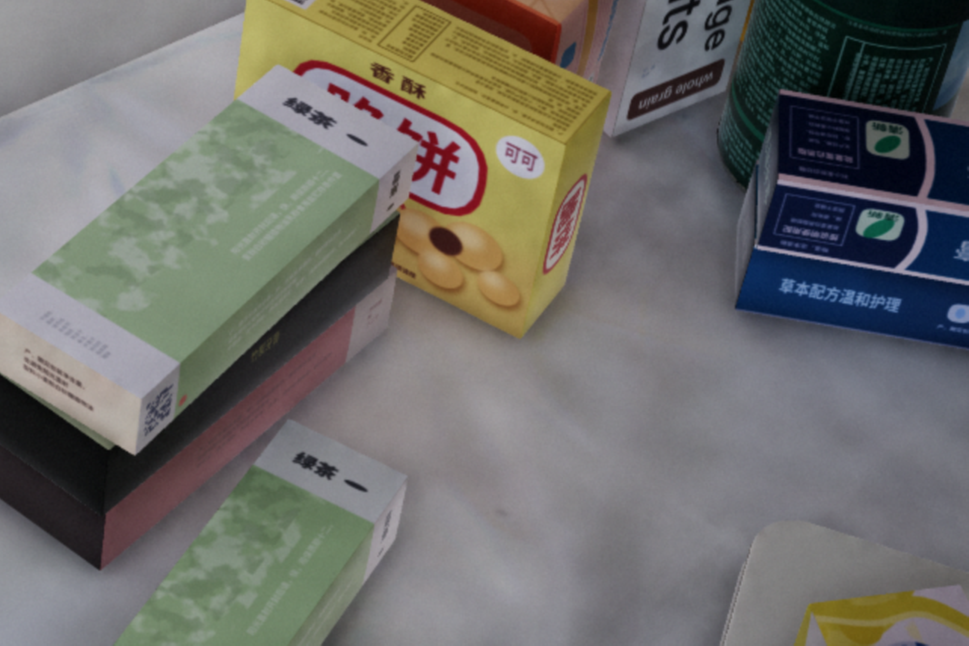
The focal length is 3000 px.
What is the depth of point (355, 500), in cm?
116.2
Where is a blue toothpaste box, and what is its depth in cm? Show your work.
Location: (880, 186)
Edges: (856, 265), (883, 107)
Span in the image = sqrt((883 - 856)^2 + (265 - 107)^2) = 160 px
Actual span ≈ 7.1 cm
Distance from the camera = focal length * actual span / span in the image = 3000 * 7.1 / 160 = 133.1 cm
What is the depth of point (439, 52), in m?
1.244
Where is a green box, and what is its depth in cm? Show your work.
Location: (135, 267)
Edges: (136, 182), (271, 326)
Span in the image = sqrt((271 - 136)^2 + (326 - 182)^2) = 197 px
Actual span ≈ 7.7 cm
Distance from the camera = focal length * actual span / span in the image = 3000 * 7.7 / 197 = 117.3 cm
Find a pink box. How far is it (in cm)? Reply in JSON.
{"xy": [64, 526], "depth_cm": 116.9}
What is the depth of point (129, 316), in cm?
112.3
